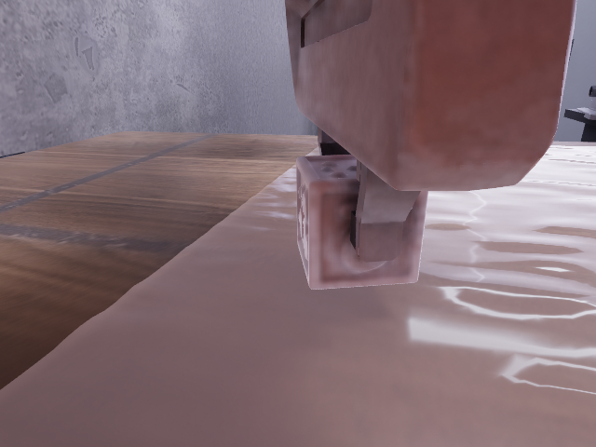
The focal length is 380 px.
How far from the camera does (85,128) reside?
724 millimetres

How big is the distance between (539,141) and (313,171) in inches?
4.00

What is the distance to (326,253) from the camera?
0.173 meters

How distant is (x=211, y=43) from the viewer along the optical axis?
3.780 ft

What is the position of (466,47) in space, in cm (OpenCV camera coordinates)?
(3.3, -3.4, 7.5)

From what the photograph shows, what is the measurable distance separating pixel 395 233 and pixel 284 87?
1.826 metres

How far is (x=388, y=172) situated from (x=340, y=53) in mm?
60

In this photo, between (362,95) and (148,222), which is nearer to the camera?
(362,95)

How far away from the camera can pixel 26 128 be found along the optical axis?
24.03 inches

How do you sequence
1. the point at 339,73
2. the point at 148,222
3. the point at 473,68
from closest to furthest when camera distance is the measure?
1. the point at 473,68
2. the point at 339,73
3. the point at 148,222

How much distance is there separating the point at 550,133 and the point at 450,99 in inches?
0.97

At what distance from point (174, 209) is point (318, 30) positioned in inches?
8.31

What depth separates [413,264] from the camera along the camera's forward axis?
17.8 centimetres

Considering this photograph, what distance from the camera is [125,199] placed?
36.3cm

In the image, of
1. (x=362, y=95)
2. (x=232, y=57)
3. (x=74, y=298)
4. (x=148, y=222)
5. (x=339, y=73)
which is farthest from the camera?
(x=232, y=57)

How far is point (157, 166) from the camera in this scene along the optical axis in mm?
491

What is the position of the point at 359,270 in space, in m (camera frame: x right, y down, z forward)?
(0.028, 0.022, 0.177)

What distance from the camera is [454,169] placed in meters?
0.084

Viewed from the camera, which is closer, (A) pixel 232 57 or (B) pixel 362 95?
(B) pixel 362 95

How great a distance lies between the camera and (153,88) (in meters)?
0.906

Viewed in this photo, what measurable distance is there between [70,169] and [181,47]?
2.138ft

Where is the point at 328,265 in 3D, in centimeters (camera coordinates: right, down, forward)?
(1.4, 1.9, 17.6)

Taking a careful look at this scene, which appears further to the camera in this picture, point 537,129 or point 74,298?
point 74,298
